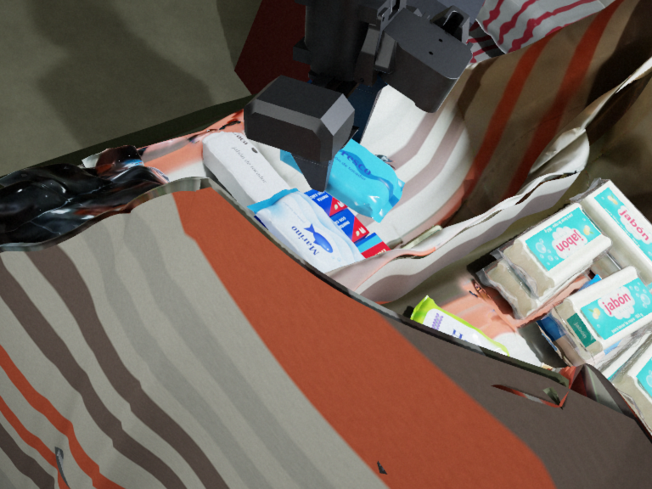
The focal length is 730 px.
In camera coordinates, the light blue soap bar seen at (379, 184) has a depth of 561 millimeters.
The wrapped soap bar seen at (575, 250) lies at roughly 686 millimeters from the camera.
Pixel (312, 91) appears at a camera distance of 460 millimeters.
Taking depth into account, the wrapped soap bar seen at (575, 250) and pixel (227, 205) are 466 millimeters apart.
